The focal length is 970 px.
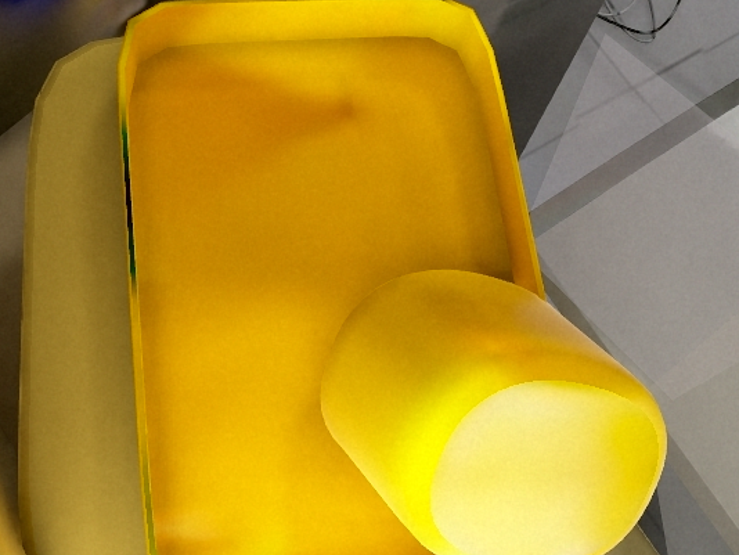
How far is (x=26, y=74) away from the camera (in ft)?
1.257

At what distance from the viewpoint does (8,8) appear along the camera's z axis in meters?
0.346

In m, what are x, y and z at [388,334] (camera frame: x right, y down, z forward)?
(0.005, 0.014, 0.242)

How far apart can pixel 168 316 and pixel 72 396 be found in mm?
34

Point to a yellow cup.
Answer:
(483, 425)

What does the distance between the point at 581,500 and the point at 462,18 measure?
157 millimetres

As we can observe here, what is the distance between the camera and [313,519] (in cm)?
27.5

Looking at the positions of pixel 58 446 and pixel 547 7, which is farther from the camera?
pixel 547 7

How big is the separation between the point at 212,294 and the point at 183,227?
0.90 inches

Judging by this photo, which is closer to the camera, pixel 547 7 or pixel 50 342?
pixel 50 342

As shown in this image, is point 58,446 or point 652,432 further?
point 58,446

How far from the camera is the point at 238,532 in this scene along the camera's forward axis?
0.272 m

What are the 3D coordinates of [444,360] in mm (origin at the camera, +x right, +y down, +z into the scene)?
(18, 19, 223)

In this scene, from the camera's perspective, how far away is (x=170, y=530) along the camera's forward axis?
0.887 feet

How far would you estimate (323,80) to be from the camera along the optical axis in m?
0.319

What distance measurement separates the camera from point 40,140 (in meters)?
0.307

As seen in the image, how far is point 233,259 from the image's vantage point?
0.297 metres

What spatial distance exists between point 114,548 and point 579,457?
0.421 ft
